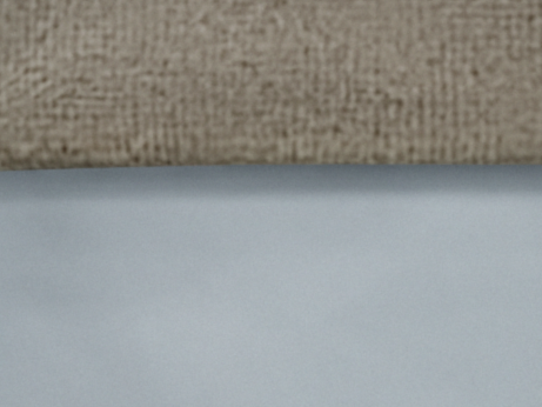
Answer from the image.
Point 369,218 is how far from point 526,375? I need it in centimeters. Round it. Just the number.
4
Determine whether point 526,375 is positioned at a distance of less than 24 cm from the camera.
Yep.
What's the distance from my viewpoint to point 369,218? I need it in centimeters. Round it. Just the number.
20
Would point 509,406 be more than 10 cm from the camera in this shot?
Yep.
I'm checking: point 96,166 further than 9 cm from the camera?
Yep.
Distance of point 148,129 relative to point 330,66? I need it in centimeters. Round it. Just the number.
4
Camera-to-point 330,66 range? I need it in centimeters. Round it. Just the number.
19
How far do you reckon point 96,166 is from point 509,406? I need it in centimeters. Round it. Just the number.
10
